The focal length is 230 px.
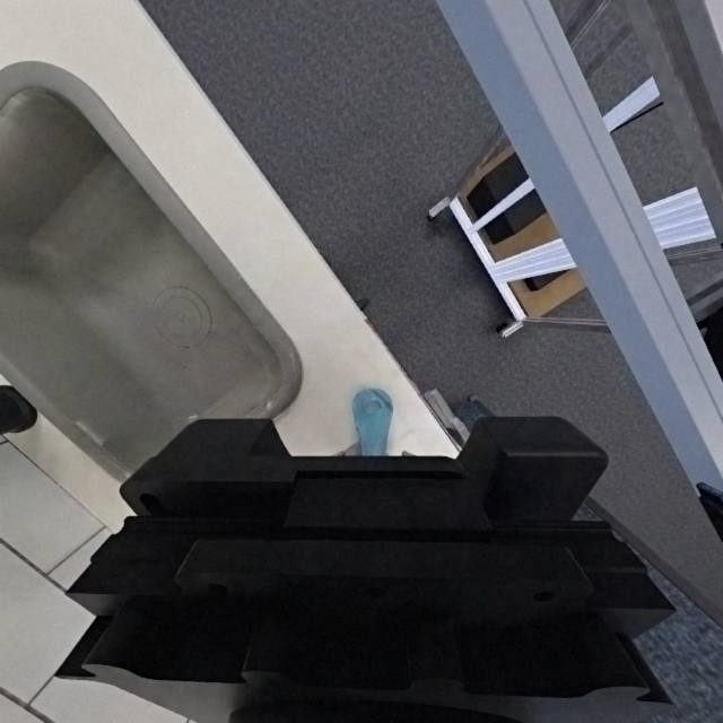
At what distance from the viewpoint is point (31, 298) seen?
186mm

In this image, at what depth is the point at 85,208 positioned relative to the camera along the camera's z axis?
0.194m

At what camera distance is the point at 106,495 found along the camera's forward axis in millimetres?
186

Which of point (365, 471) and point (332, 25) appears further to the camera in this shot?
point (332, 25)

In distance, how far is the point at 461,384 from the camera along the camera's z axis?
86.0 cm

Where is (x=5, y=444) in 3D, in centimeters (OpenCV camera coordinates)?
(-27.3, 6.4, 17.5)

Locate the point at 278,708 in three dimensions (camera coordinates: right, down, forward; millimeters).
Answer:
(-12, 51, 33)

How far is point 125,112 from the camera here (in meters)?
0.129

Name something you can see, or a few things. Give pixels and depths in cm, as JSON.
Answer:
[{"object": "blue brush", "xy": [367, 430], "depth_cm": 15.8}]

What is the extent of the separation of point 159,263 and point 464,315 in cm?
81.4

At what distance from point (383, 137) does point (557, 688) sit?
990 mm

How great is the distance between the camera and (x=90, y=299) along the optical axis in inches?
8.47

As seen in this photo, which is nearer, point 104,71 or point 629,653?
point 629,653

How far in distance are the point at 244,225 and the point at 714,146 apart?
242 mm

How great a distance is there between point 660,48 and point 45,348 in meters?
0.409

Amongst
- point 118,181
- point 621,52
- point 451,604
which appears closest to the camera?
point 451,604

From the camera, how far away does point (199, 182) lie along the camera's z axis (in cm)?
13.5

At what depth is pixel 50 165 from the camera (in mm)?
161
